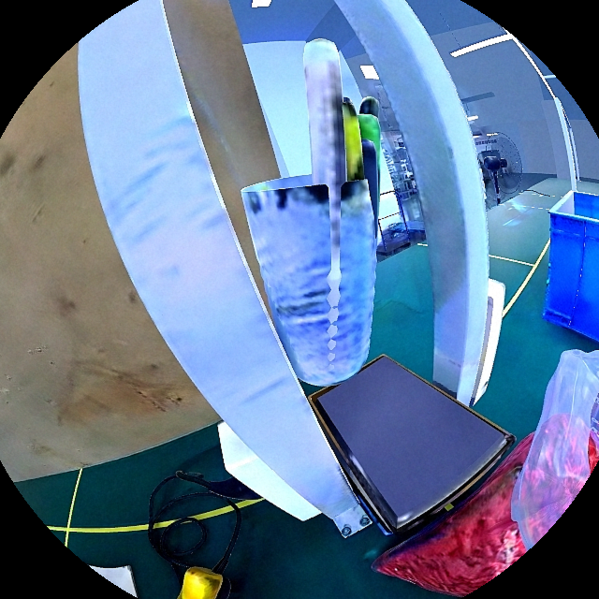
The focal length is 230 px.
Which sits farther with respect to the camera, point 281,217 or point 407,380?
point 407,380

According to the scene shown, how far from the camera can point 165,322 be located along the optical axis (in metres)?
0.079

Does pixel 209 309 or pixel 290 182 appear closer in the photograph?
pixel 209 309

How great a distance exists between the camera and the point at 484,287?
163mm

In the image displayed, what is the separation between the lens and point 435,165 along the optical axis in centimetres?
12.8

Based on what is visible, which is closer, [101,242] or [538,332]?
[101,242]

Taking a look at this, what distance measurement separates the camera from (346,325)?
9.7 centimetres

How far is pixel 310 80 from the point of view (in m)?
0.046

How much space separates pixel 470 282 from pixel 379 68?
0.602 feet

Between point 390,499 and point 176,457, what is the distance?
439 millimetres

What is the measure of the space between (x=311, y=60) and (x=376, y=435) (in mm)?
236

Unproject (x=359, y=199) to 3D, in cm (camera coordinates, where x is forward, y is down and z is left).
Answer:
(7.0, -3.2, -2.0)

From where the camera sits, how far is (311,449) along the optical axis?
13.2 centimetres

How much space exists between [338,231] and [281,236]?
0.061 feet

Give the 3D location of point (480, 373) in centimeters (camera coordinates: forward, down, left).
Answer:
(21.0, 8.8, -21.5)

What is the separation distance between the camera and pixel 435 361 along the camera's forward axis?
0.741 ft

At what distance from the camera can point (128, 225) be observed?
0.211 ft
